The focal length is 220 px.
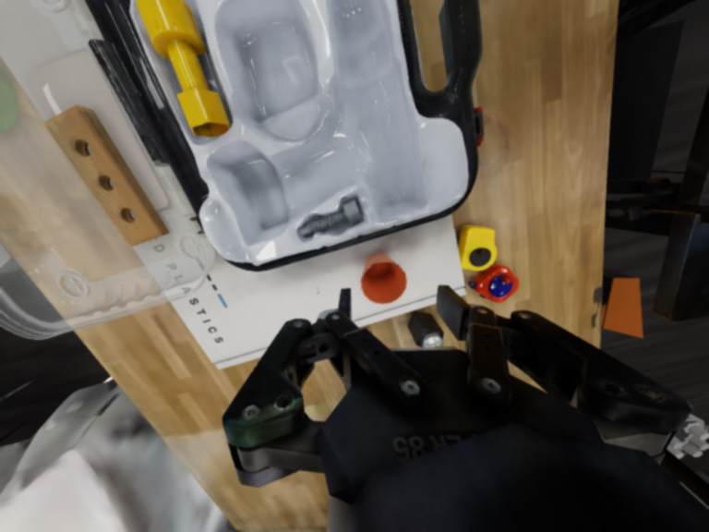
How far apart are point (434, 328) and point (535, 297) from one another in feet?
0.66

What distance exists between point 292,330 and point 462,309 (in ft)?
0.31

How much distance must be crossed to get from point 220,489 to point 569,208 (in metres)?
0.93

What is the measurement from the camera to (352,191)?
170mm

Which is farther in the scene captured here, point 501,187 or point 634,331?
point 634,331

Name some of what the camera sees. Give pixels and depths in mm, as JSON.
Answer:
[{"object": "yellow tape measure", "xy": [485, 250], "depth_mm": 313}, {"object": "orange cup", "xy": [379, 287], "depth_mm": 229}, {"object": "red tape measure", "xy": [496, 279], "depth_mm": 345}, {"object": "grey toy bolt", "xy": [353, 212], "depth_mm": 170}, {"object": "brown wooden block", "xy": [119, 201], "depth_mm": 205}]

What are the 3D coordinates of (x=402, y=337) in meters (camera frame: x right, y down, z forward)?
(0.089, 0.132, 0.409)

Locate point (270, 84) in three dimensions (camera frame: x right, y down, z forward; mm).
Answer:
(-65, -140, 171)

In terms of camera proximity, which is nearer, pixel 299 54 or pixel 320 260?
pixel 299 54

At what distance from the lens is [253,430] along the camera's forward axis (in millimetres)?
64

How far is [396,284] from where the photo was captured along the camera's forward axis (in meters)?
0.22

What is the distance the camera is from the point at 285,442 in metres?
0.07

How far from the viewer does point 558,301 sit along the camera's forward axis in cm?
39.0

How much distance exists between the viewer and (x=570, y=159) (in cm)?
31.7

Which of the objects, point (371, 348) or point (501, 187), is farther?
point (501, 187)

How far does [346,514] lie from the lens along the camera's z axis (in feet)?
0.14

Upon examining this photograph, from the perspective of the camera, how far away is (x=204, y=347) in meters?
0.28

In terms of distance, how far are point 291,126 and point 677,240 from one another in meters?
0.51
